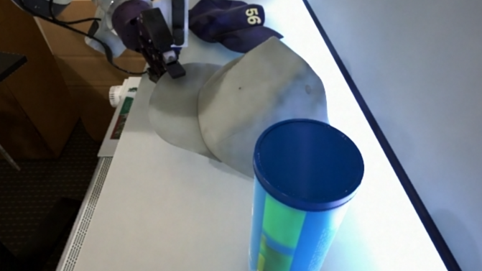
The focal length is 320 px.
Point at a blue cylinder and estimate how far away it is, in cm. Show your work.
Pixel: (302, 158)
Opposite edges: (254, 151), (363, 178)
Span in the image = √((363 − 254)² + (178 − 151)²) = 112 px
Real span ≈ 7.6 cm
Distance from the camera = focal length × real span / span in the image = 320 × 7.6 / 112 = 21.7 cm
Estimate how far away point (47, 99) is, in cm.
138.9
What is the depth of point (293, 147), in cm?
23.4
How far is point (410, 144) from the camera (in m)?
0.409
